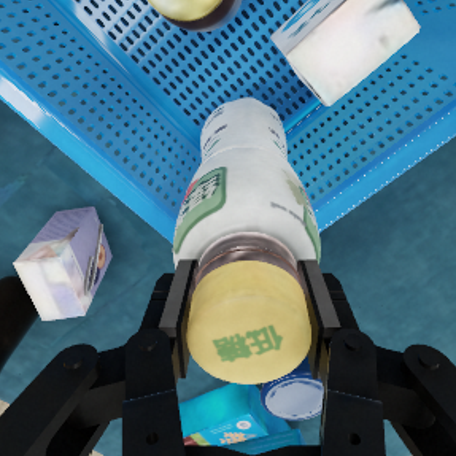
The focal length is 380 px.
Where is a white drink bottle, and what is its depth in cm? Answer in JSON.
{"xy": [242, 210], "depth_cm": 14.4}
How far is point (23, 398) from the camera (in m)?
0.091
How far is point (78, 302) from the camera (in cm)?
33.0
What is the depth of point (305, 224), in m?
0.151
